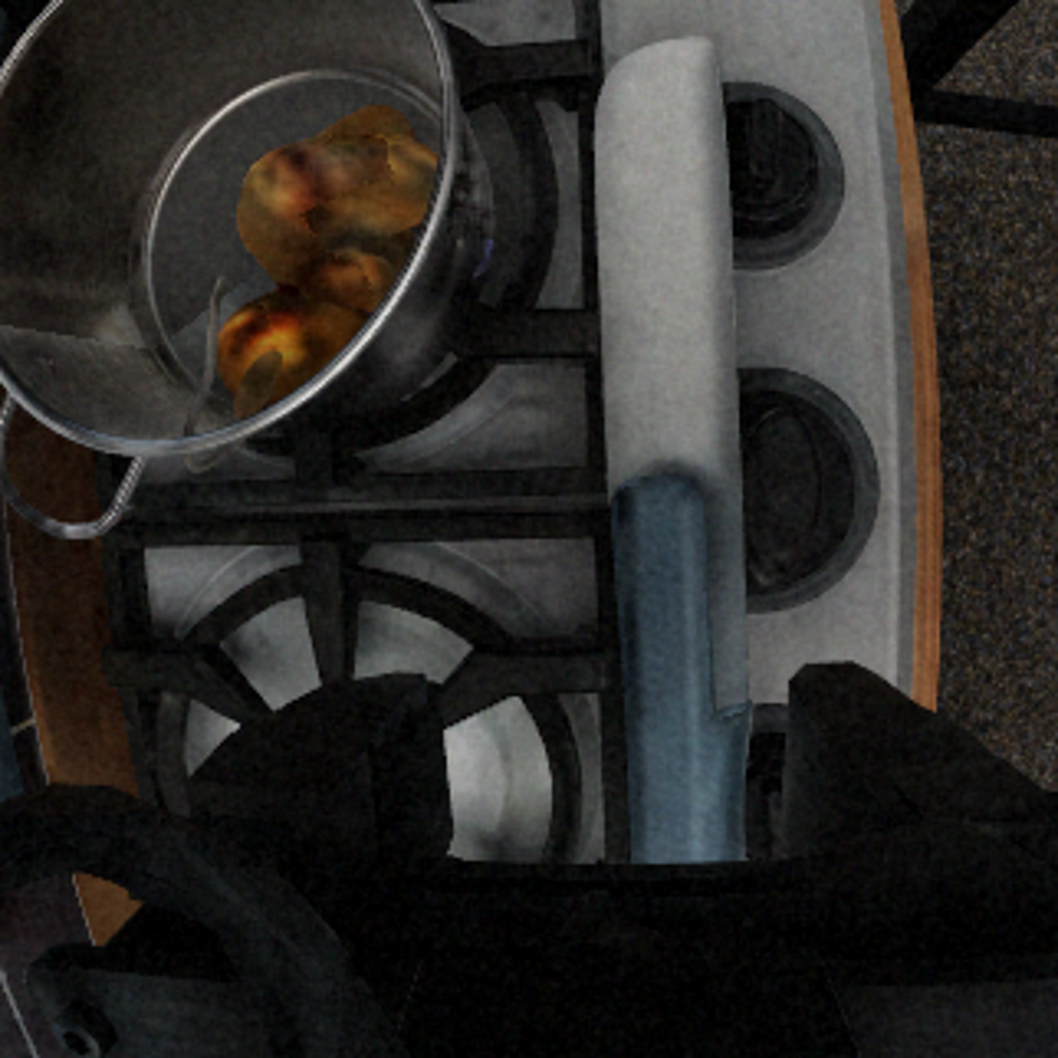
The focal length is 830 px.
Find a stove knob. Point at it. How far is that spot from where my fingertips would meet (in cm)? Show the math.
Where the fingertips would meet: pixel (612, 758), depth: about 11.5 cm
Stove knob: pixel (809, 494), depth: about 17.5 cm
Forward = object depth - fingertip depth = 17.5 - 11.5 = 6.0 cm
Right of the fingertips: about 4.3 cm
Down from the fingertips: about -3.8 cm
Total distance = sqrt(forward^2 + right^2 + down^2) = sqrt(6.0^2 + 4.3^2 + (-3.8)^2) = 8.3 cm
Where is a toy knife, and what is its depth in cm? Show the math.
Location: (635, 205)
Opposite edges: (604, 453), (738, 447)
Size in the image = sqrt((738 - 604)^2 + (453 - 447)^2) = 134 px
Real size: about 2.9 cm
Distance = focal length * real size / size in the image = 830 * 2.9 / 134 = 18.0 cm
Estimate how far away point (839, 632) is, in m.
0.20
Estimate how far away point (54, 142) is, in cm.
12.7
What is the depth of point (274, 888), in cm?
2.8
